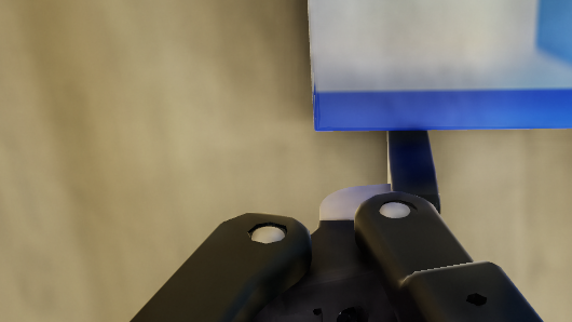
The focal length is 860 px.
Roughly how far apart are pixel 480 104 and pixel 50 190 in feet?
0.299

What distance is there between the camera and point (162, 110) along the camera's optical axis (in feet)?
0.562

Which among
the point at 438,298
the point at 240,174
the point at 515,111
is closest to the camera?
the point at 438,298

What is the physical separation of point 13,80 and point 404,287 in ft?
0.333

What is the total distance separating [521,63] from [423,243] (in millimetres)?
45

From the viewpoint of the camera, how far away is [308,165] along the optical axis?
17.3 centimetres

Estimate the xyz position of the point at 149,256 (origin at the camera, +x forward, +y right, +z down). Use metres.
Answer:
(0.186, -0.029, 0.020)

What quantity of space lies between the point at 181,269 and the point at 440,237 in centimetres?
3.5

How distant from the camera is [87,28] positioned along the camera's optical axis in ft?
0.543

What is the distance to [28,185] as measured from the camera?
182 mm

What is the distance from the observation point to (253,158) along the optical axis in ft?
0.571

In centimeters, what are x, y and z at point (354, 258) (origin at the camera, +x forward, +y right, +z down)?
(12.3, 1.0, 1.4)

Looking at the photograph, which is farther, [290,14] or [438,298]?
[290,14]

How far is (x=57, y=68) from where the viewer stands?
0.557ft

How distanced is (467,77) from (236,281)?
60 mm

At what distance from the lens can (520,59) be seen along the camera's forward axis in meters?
0.143

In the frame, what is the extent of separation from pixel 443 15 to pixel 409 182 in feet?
0.093

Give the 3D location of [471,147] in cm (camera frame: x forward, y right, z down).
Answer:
(16.8, 3.7, -0.3)

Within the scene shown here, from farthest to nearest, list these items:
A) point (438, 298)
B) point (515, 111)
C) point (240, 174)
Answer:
point (240, 174) > point (515, 111) > point (438, 298)

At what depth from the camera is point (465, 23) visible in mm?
141

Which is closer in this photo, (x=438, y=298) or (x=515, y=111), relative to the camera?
(x=438, y=298)

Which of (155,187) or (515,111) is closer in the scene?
(515,111)

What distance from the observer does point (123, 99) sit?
0.171 metres
